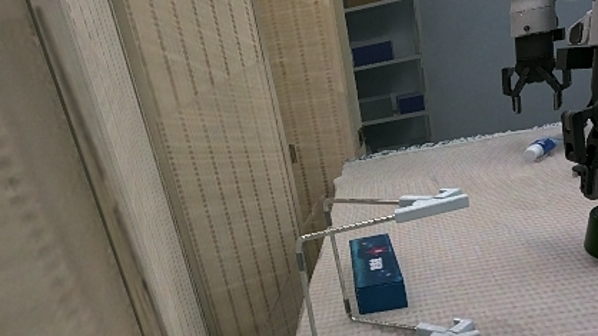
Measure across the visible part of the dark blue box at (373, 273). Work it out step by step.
Actual span ≈ 5.8 cm
Endpoints: (353, 277), (400, 269)
Span in pixels = √((400 - 353)² + (277 - 269)²) = 48 px
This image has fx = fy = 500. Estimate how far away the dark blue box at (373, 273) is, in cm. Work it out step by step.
Distance = focal length × actual span / span in pixels = 500 × 5.8 / 48 = 60.4 cm
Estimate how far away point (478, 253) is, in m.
0.706
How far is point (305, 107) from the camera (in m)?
1.557
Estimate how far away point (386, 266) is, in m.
0.635
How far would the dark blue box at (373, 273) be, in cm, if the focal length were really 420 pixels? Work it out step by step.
Distance = focal length × actual span / span in pixels = 420 × 5.8 / 48 = 50.8 cm
